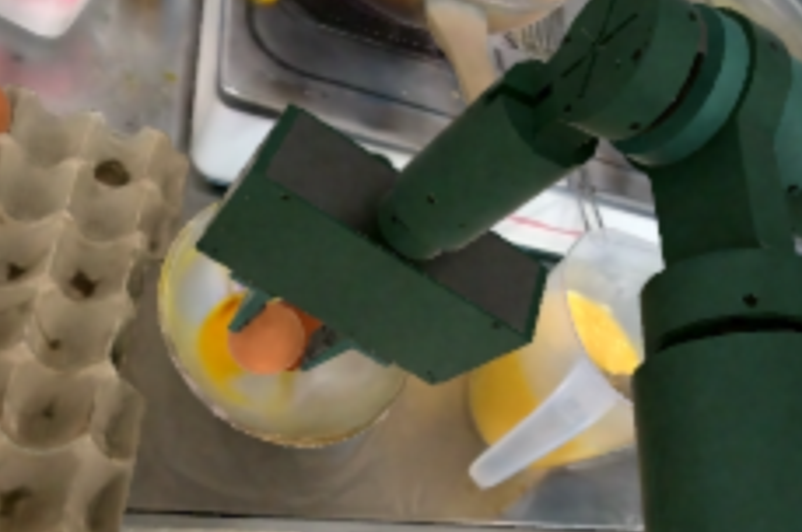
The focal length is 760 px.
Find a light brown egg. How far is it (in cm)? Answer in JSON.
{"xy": [260, 341], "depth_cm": 46.2}
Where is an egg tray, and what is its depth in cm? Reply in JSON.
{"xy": [29, 432], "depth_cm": 46.4}
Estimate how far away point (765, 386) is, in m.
0.168
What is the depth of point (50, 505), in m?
0.440
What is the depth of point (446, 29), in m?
0.534
